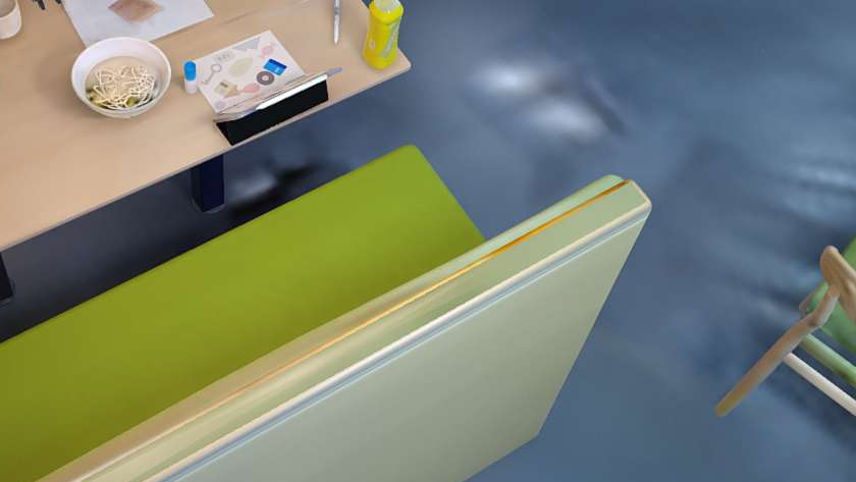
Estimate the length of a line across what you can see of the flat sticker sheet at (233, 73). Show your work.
True size: about 22.0 cm
Edge pixels: (199, 89), (286, 51)
Size in the image = sqrt((286 - 199)^2 + (89 - 51)^2) = 95 px
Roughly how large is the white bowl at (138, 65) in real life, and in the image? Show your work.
True size: about 20.6 cm
Edge pixels: (71, 77), (170, 77)
Size in the image = 170 - 71 = 99 px
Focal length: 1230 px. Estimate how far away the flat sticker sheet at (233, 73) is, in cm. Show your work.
Distance = focal length * true size / size in the image = 1230 * 22.0 / 95 = 284.8 cm
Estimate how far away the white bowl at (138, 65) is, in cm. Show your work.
Distance = focal length * true size / size in the image = 1230 * 20.6 / 99 = 255.9 cm
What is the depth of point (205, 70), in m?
2.707
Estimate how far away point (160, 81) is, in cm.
260.2
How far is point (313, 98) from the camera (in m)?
2.655
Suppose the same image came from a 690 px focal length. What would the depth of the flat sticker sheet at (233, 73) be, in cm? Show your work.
Distance = focal length * true size / size in the image = 690 * 22.0 / 95 = 159.8 cm
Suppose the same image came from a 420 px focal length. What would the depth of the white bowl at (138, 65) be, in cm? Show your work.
Distance = focal length * true size / size in the image = 420 * 20.6 / 99 = 87.4 cm
